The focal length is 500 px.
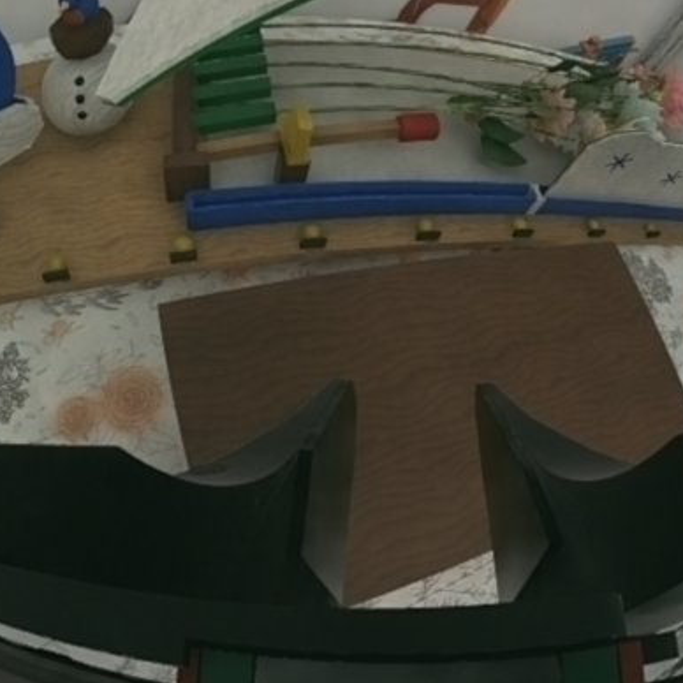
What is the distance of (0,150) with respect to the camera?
0.919 feet

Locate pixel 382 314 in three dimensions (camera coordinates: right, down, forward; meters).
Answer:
(0.023, -0.015, 0.276)

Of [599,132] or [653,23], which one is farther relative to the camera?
[653,23]

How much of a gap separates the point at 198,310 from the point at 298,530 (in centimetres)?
19.1

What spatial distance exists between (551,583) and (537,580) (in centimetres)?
1.0

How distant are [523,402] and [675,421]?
0.13 m

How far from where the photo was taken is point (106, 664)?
0.24 metres

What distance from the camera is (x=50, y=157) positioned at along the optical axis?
363 millimetres

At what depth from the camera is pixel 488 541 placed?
234 mm

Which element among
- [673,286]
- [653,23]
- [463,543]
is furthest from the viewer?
[653,23]

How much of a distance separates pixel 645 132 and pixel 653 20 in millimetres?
495

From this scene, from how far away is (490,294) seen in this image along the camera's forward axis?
0.30m

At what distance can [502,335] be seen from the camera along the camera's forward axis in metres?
0.29

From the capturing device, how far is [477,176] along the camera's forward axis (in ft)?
1.47

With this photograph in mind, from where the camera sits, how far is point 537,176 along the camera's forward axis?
46.9cm

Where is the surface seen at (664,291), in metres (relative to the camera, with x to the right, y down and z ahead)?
(0.349, -0.059, 0.465)
